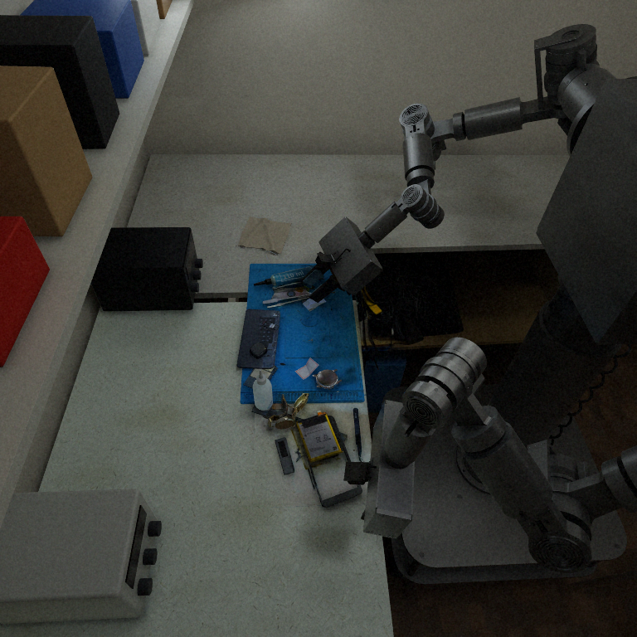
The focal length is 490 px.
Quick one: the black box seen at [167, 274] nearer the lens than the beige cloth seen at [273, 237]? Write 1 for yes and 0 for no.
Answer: 1
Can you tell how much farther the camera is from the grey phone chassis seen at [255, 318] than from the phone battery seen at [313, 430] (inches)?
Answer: around 7.2 inches
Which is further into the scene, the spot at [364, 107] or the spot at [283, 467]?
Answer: the spot at [364, 107]
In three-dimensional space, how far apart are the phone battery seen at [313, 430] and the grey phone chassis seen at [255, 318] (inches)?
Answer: around 12.1 inches
